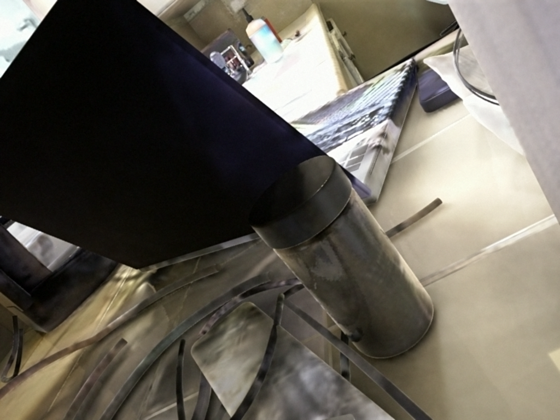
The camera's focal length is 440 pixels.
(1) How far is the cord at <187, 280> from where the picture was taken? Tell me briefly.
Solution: Estimated at 0.426 m.
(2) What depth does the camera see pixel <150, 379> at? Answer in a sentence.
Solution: I'd say 0.337 m.
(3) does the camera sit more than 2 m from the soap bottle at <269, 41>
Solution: no
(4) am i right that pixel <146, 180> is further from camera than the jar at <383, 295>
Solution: yes
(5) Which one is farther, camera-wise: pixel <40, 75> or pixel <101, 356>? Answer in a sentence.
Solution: Pixel <101, 356> is further.
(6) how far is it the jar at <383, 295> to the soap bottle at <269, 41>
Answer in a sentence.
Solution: My estimate is 1.320 m.
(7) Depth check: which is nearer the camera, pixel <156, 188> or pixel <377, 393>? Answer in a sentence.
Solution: That would be pixel <377, 393>.
